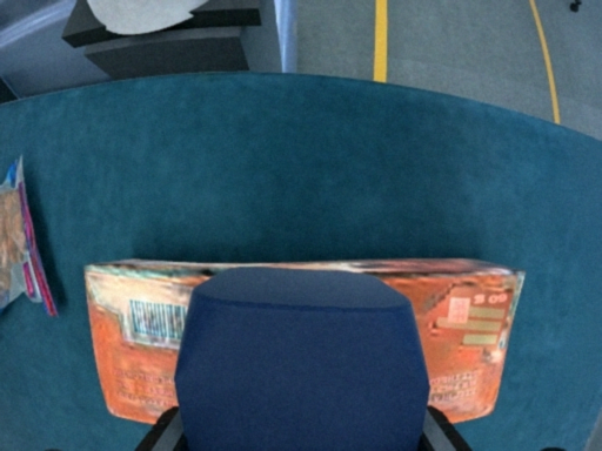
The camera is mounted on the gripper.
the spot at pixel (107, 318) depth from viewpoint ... 13 cm
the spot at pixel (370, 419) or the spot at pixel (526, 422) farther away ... The spot at pixel (526, 422)
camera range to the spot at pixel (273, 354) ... 6 cm
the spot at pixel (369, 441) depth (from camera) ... 6 cm
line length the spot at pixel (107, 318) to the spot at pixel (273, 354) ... 12 cm
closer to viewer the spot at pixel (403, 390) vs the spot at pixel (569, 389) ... The spot at pixel (403, 390)
